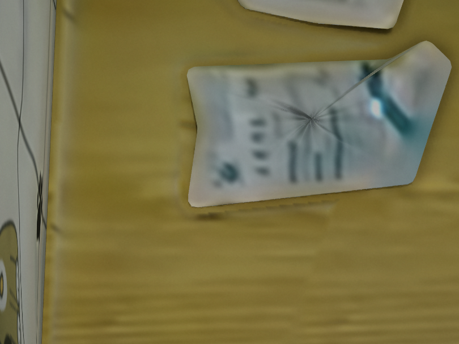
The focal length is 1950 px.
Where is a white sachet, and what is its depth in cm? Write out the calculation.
Pixel: (329, 125)
Edges: (196, 137), (437, 110)
Span in pixels = √((437 − 196)² + (137 − 110)²) = 243 px
True span ≈ 12.2 cm
Depth = focal length × true span ÷ span in pixels = 1950 × 12.2 ÷ 243 = 97.9 cm
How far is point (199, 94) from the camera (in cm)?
98.6
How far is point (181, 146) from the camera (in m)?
0.98
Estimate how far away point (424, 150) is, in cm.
98.1
